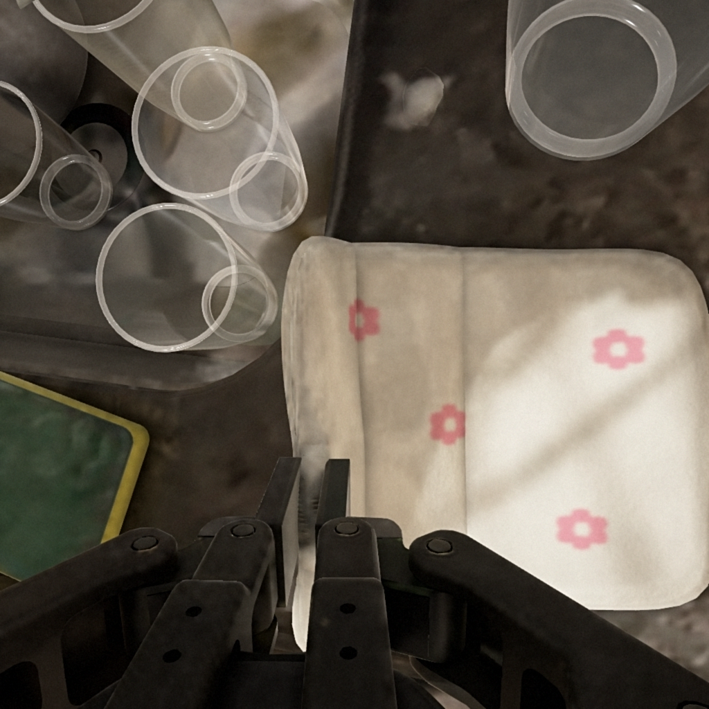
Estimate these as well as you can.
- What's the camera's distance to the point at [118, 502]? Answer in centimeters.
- That's 24.9 cm.
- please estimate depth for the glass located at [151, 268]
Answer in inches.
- 13.9 in.
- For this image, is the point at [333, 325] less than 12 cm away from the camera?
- no
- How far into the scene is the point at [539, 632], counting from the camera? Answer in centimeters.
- Depth: 8.7 cm.
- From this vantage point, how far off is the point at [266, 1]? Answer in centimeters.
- About 41.9 cm from the camera.
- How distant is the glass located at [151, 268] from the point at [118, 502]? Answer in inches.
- Around 6.3 in, point to point.
